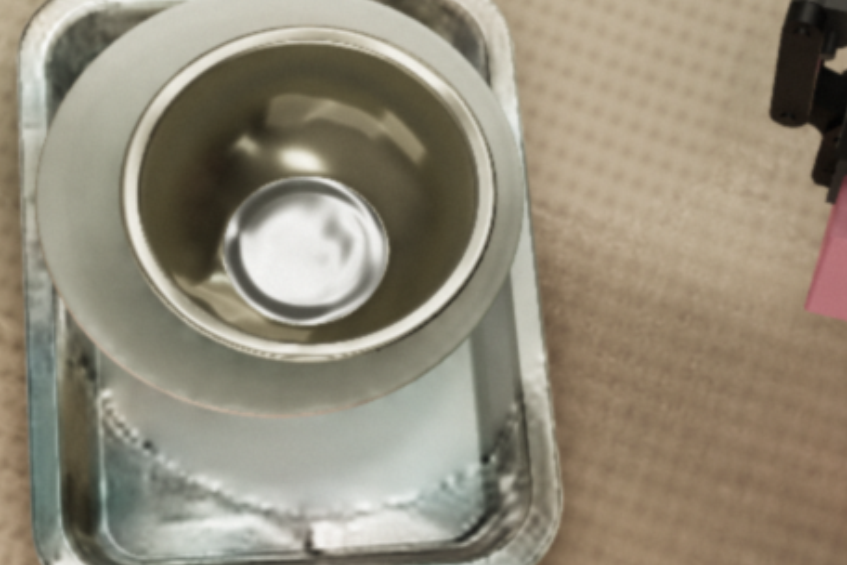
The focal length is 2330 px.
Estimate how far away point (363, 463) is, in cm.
86.2
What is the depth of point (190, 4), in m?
0.918
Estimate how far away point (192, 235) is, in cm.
89.0
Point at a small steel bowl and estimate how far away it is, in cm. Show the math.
Position in the image: (322, 151)
Edges: (143, 275), (471, 111)
Span in the image = √((471 - 143)² + (275 - 111)²) = 367 px
Actual span ≈ 13.6 cm
Depth = focal length · actual span / span in the image = 2330 · 13.6 / 367 = 86.3 cm
